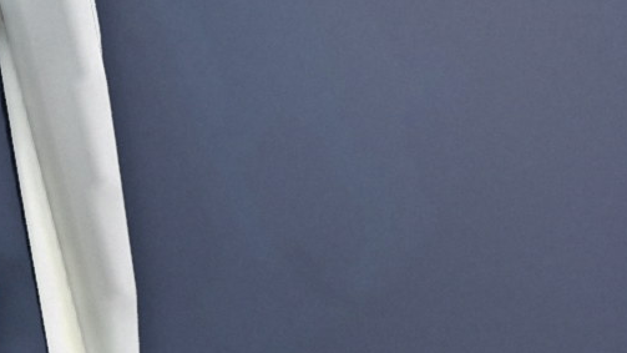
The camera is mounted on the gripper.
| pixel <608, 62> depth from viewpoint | 265 millimeters |
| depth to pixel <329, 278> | 253 millimeters |
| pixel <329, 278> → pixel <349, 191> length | 18 millimeters |
